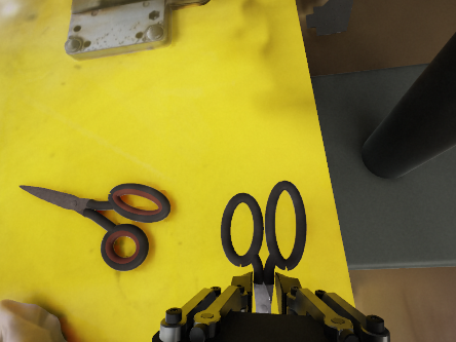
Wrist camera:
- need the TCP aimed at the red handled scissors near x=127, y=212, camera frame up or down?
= up
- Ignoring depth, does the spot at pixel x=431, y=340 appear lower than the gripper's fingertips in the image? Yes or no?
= Yes.
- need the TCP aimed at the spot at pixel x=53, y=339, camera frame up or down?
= down
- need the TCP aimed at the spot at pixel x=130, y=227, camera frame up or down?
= up
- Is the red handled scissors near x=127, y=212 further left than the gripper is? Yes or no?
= Yes.
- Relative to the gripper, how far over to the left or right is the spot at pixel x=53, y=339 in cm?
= left: 19
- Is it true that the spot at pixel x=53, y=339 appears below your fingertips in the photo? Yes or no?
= Yes.
